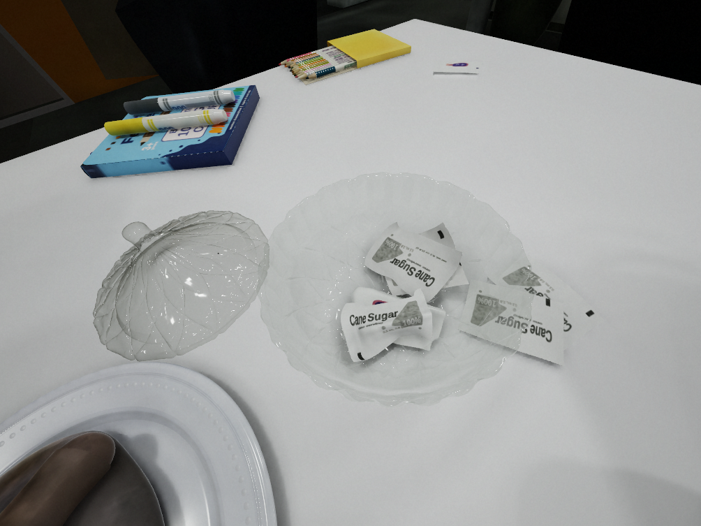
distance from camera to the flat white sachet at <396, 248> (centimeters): 16.2
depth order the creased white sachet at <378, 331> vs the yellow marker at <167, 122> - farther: yellow marker
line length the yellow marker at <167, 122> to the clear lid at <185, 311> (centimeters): 24.6
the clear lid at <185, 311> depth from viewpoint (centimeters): 15.6
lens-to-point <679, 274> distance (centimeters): 15.3
